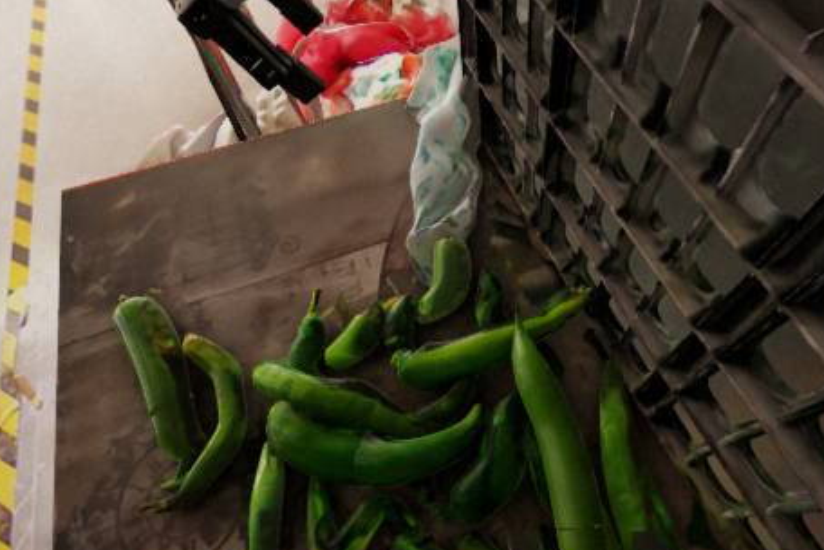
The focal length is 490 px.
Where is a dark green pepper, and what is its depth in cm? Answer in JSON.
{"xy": [496, 460], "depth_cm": 26.7}
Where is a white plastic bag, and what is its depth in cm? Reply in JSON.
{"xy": [443, 199], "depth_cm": 37.1}
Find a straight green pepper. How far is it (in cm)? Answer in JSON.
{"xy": [150, 359], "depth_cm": 29.9}
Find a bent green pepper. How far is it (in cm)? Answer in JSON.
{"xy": [192, 487], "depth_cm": 27.7}
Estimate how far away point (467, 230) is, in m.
0.354
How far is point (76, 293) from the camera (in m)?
0.352
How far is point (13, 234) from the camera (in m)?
1.291
